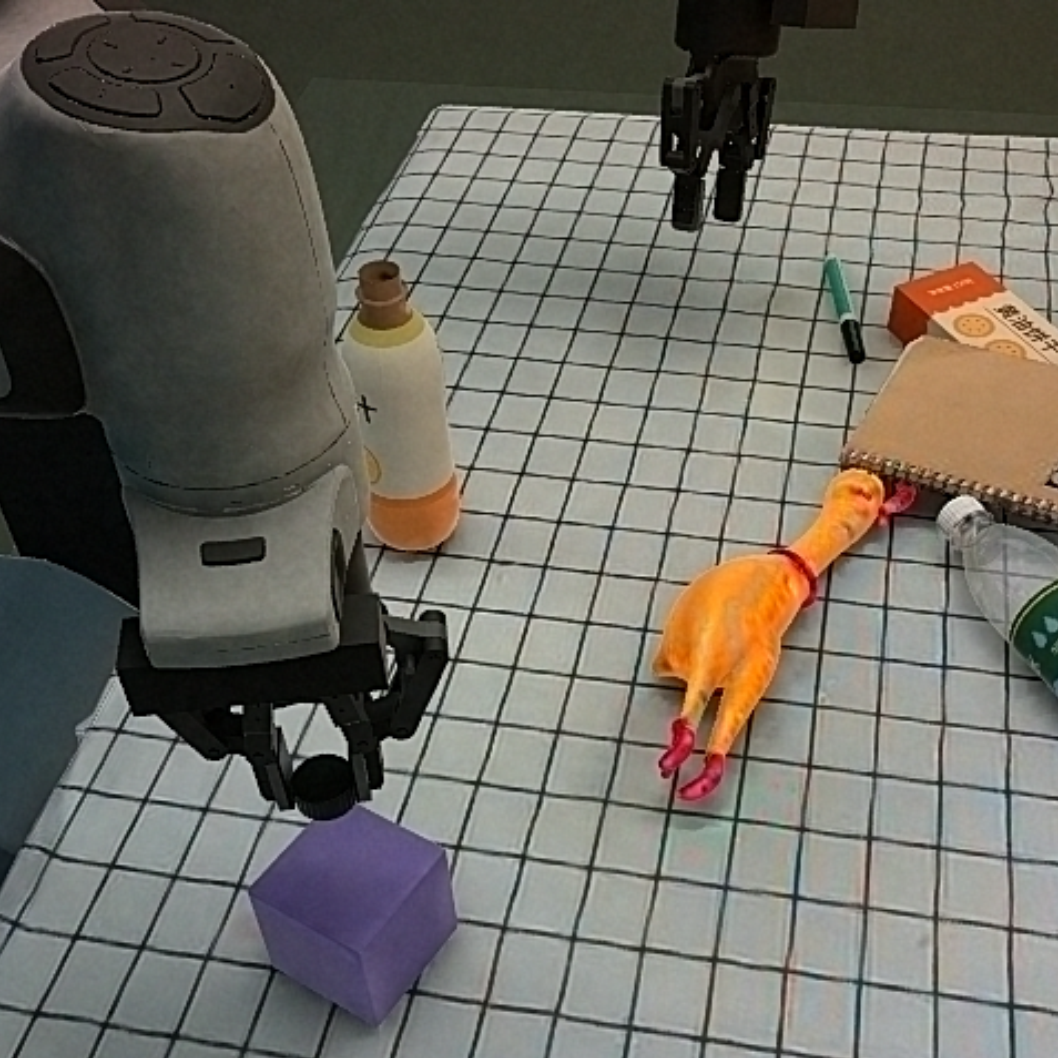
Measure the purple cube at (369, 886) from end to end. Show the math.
Actual size ≈ 10.2 cm
Edges: (295, 980), (413, 832)
Apparent size = √((413 − 295)² + (980 − 832)²) = 189 px
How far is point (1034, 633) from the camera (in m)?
0.865
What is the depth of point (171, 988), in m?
0.750
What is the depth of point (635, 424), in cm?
108.4
